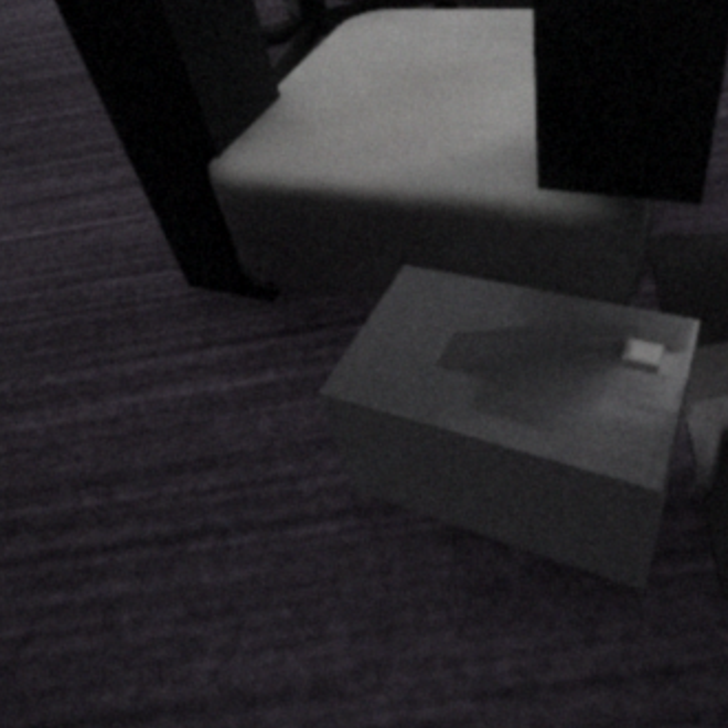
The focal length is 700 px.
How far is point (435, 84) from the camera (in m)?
0.832
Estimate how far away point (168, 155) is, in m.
0.813
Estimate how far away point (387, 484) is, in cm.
65.7
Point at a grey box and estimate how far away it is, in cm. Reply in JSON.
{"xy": [550, 384], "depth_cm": 56.8}
